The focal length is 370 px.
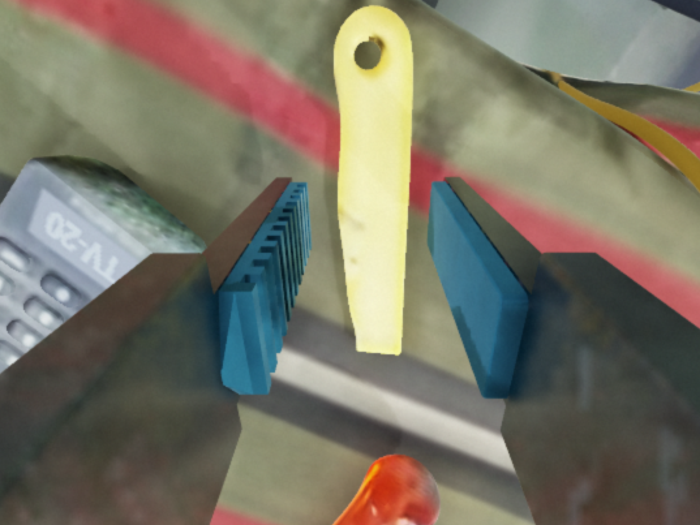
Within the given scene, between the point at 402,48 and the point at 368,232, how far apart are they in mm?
44

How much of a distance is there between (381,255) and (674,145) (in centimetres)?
8.4

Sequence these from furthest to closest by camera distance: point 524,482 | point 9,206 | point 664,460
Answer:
point 9,206
point 524,482
point 664,460

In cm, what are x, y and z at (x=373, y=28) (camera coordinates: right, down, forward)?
(0.5, -5.3, 8.3)

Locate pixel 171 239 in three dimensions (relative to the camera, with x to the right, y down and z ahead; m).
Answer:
(-0.045, -0.006, 0.095)

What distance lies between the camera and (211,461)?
0.137 ft

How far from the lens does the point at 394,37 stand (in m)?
0.08

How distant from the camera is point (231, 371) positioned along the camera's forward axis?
0.05 metres

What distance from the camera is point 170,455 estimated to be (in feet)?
0.11

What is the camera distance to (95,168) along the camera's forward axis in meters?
0.09

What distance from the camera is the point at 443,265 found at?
2.79 inches

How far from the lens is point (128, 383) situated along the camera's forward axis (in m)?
0.03

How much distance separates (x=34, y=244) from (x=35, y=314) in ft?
0.06

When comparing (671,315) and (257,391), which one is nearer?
(671,315)

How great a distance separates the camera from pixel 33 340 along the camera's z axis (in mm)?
96

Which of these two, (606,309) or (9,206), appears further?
(9,206)

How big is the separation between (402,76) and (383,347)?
71 millimetres
